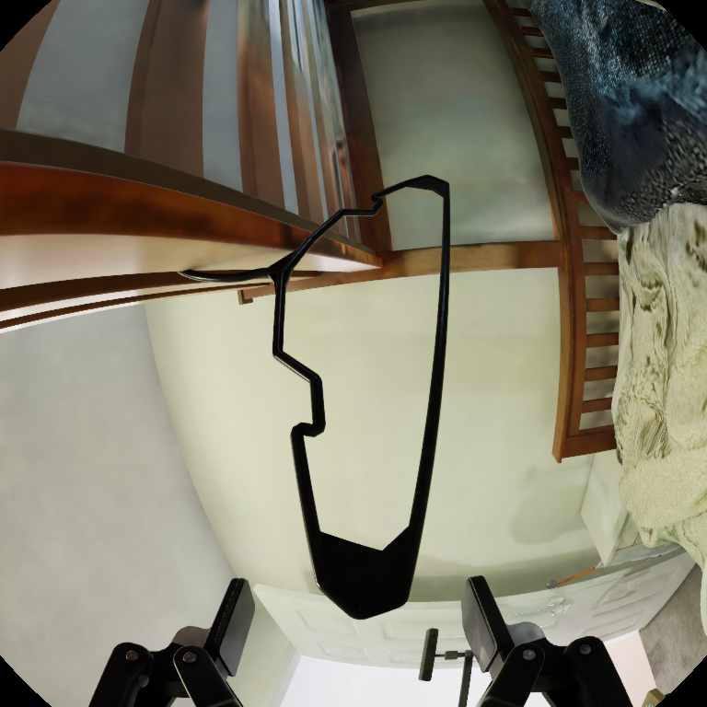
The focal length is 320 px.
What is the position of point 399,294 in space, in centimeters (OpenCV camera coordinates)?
(13.7, -17.9, 94.9)

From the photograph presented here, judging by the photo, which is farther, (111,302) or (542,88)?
(542,88)

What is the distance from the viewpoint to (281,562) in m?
1.375

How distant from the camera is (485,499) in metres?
1.044

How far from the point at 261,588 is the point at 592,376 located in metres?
1.438

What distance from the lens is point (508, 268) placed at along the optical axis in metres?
0.721

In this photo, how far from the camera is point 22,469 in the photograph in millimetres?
560

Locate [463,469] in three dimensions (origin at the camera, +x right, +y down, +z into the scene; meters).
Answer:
(0.388, 0.408, 1.035)

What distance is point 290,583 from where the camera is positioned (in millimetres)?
1414

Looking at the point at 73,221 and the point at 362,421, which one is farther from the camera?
the point at 362,421

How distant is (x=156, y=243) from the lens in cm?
12.5

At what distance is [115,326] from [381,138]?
119.1 centimetres

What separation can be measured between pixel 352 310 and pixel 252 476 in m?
0.827

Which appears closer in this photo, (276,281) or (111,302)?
(276,281)

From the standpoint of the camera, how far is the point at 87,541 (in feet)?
2.387

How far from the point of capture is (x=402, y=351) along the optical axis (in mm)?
988

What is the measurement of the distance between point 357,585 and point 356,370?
92.2 centimetres
